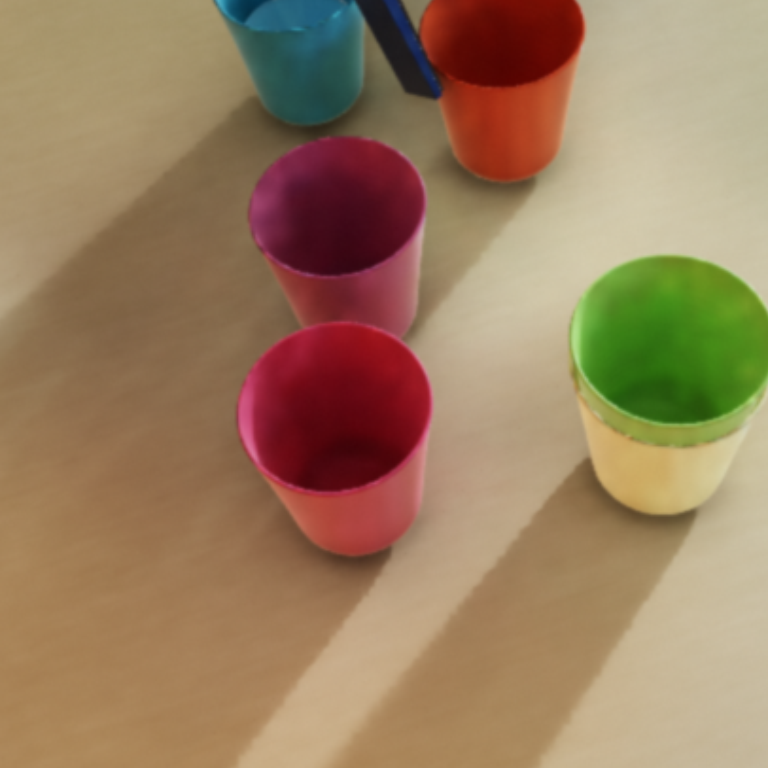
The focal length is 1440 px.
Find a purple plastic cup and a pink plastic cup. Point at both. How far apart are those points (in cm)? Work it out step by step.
Purple plastic cup: pixel (354, 261), depth: about 69.5 cm
Pink plastic cup: pixel (345, 432), depth: about 63.3 cm
Gap in the image plane: about 7.5 cm
Depth gap = 69.5 - 63.3 = 6.2 cm
Total distance = sqrt(gap in the image plane^2 + depth gap^2) = sqrt(7.5^2 + 6.2^2) = 9.7 cm
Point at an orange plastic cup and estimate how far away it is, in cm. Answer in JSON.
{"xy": [477, 55], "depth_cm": 72.1}
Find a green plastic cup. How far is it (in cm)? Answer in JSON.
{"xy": [691, 339], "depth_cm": 59.3}
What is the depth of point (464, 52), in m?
0.715
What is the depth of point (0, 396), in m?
0.682
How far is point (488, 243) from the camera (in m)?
0.702
